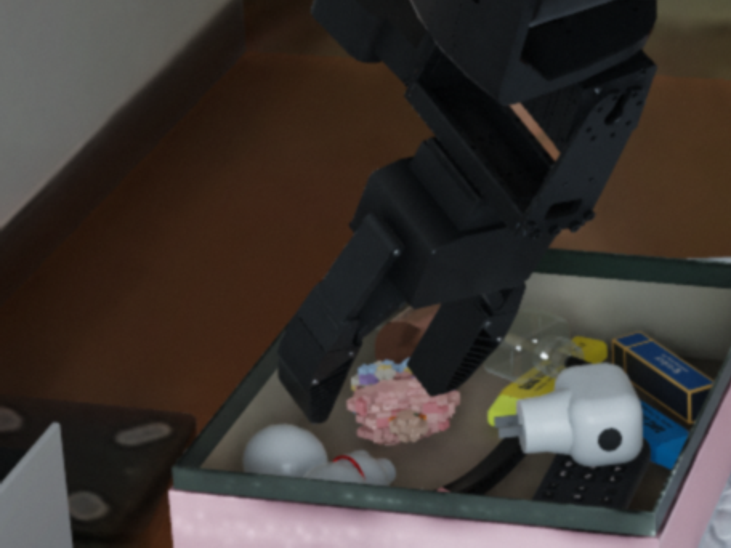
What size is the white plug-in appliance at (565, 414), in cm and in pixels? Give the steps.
True span ~ 6.4 cm
Edges: (516, 414), (642, 414)
Span in the image = 642 - 516 = 126 px
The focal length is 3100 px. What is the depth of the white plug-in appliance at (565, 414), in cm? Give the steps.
Distance from the camera = focal length * true span / span in the image = 3100 * 6.4 / 126 = 157.5 cm
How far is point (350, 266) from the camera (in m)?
1.433
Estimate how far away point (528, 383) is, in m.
1.640
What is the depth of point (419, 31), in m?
1.439
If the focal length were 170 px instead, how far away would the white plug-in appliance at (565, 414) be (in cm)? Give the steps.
Distance from the camera = focal length * true span / span in the image = 170 * 6.4 / 126 = 8.6 cm
